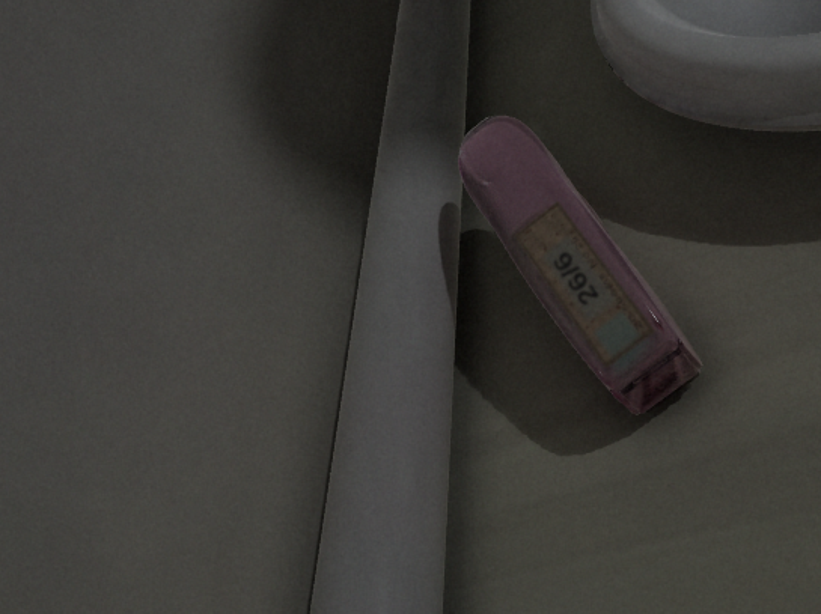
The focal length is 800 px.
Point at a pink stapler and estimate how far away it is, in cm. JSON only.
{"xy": [576, 250], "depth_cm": 21.3}
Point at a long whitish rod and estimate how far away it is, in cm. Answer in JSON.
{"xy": [389, 563], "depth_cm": 20.3}
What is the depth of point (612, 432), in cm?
22.4
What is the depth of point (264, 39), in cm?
34.7
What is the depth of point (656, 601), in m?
0.191
